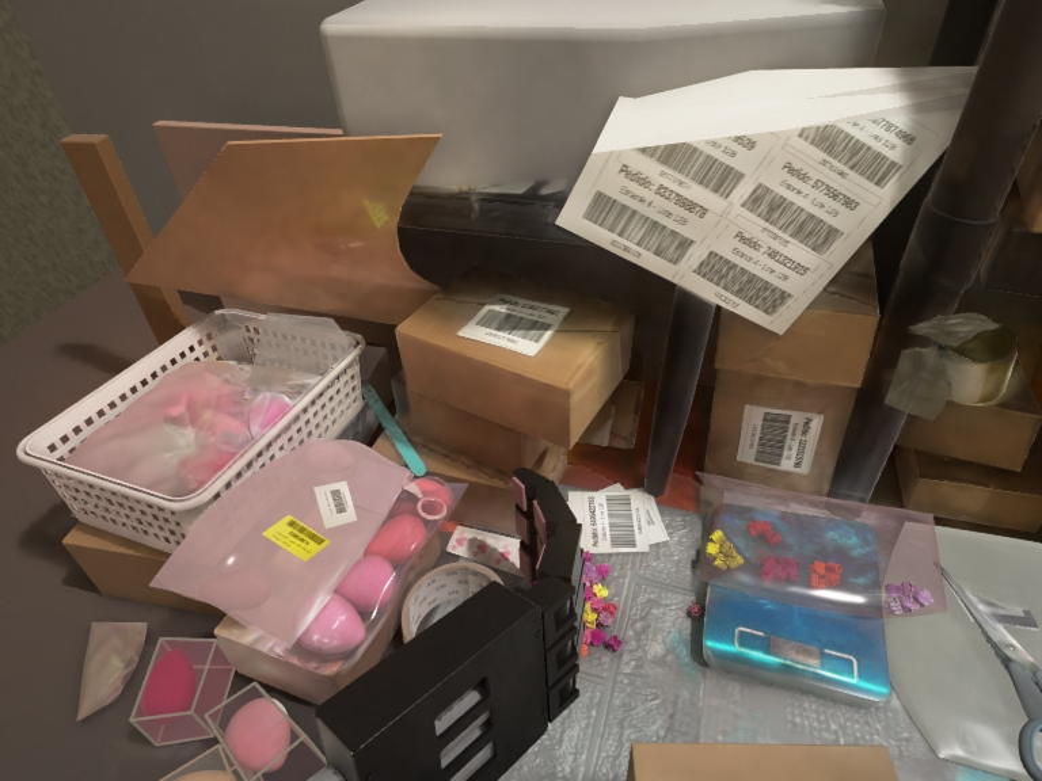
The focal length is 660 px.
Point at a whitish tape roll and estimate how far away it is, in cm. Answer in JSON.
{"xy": [433, 587], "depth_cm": 57.8}
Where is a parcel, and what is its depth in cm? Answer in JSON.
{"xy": [463, 359], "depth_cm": 54.2}
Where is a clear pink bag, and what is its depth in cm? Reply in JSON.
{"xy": [288, 528], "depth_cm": 49.6}
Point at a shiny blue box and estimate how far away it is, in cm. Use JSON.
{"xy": [734, 629], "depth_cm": 54.1}
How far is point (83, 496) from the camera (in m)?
0.55
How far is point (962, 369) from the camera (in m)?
0.51
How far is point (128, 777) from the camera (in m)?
0.50
